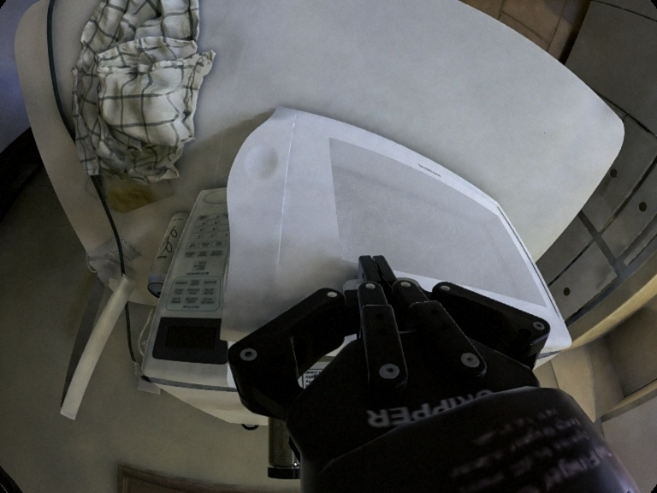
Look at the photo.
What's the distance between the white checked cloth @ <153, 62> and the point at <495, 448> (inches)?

My estimate is 16.7in.

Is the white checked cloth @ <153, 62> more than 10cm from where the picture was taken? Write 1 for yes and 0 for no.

1

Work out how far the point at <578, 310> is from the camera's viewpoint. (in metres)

Approximately 0.745m.

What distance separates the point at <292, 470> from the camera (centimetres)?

The camera is 21.2cm from the point at <292, 470>.

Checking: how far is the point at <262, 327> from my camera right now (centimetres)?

Around 9.7cm.

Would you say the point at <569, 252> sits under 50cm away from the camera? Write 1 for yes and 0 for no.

0

